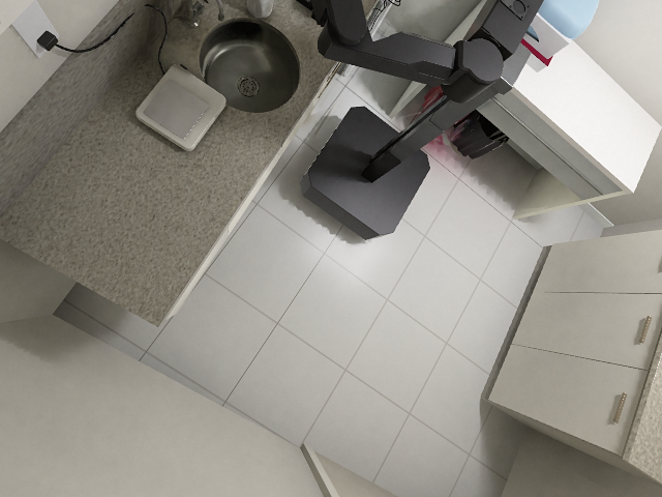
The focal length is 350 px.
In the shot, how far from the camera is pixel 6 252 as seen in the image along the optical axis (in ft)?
3.505

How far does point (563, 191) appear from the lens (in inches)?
92.38

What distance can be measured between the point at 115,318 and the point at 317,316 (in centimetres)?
111.0

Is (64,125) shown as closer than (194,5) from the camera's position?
Yes

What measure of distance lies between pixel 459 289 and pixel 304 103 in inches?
68.00

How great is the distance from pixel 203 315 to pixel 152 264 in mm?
946

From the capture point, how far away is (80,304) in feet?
5.680

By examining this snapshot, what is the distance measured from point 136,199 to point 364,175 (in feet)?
4.162

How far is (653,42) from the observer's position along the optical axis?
175.3 cm

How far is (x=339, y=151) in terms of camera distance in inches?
78.51

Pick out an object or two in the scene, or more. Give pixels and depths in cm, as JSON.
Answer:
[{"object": "white square appliance", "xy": [183, 99], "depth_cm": 108.8}]

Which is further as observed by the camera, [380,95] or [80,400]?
[380,95]

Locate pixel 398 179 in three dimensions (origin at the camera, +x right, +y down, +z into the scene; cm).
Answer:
(39.5, -40.7, 209.1)

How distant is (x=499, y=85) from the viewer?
3.584 ft

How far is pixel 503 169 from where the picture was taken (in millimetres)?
2661

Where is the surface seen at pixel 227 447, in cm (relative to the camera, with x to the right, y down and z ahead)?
(-43.6, 83.0, 142.7)

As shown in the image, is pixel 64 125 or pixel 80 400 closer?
pixel 64 125

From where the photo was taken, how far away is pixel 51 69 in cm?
82.5
